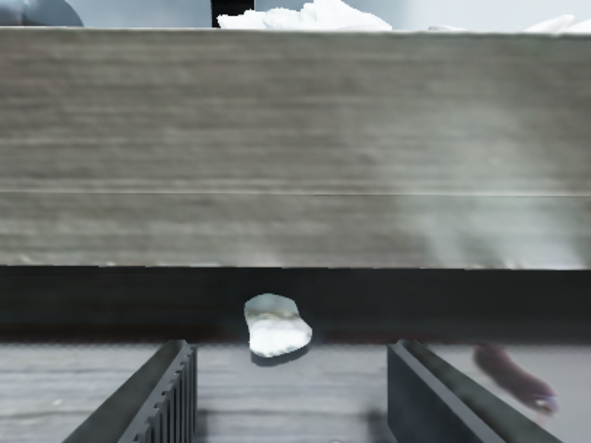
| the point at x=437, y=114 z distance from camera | 88 mm |
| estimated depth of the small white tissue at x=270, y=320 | 135 mm |
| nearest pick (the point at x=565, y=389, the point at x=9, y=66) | The point at x=9, y=66 |
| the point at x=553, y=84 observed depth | 88 mm |
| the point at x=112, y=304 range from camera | 158 mm |
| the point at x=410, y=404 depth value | 75 mm |
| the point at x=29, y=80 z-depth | 77 mm |
